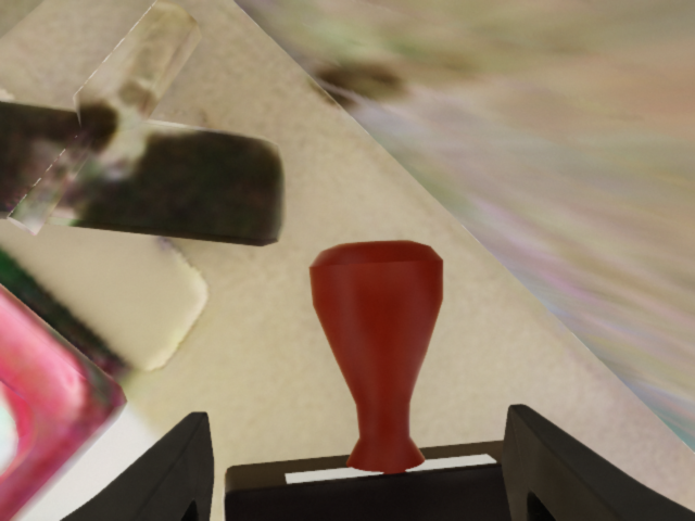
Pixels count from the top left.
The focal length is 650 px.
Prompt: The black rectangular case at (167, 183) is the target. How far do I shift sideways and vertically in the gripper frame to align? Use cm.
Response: It's 4.2 centimeters left and 2.7 centimeters up.

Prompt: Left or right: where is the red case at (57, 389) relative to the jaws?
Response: Left!

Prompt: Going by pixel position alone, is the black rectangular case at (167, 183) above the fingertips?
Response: Yes.

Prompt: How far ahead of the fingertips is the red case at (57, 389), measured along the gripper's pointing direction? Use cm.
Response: Around 2.5 centimeters to go.

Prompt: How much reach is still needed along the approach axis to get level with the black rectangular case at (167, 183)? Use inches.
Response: The black rectangular case at (167, 183): 2.2 inches.

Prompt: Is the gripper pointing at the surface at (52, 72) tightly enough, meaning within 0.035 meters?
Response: No

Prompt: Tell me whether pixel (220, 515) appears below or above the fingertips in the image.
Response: In the image, pixel (220, 515) is below the fingertips.

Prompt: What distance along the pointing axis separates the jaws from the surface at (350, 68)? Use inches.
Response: Around 2.6 inches to go.

